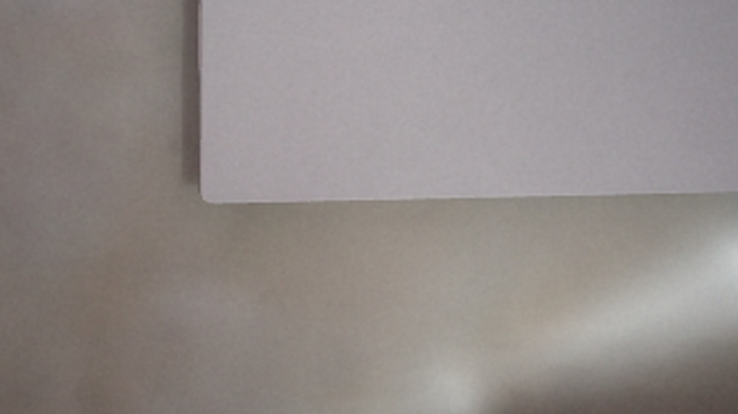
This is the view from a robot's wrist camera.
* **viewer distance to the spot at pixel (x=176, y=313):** 112mm
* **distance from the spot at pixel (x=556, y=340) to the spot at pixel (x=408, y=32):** 29mm
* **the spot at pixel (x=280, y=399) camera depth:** 116mm
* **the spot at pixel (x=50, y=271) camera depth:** 109mm
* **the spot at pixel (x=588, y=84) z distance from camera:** 107mm
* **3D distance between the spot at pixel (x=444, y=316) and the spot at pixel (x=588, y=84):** 21mm
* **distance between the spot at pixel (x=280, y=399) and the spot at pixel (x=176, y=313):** 11mm
